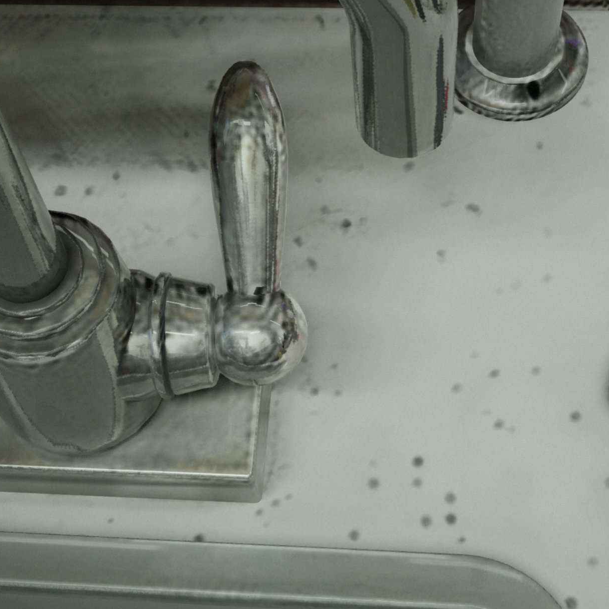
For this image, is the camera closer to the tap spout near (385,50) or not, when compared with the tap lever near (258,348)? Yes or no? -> Yes
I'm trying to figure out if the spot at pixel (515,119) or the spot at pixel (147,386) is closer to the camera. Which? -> The spot at pixel (147,386)
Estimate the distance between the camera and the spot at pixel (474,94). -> 14.9 inches
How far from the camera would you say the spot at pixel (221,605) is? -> 12.6 inches
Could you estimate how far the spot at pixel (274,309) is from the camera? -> 11.7 inches
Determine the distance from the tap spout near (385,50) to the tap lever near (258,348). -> 4.1 inches
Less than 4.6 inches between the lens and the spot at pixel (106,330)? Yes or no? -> No
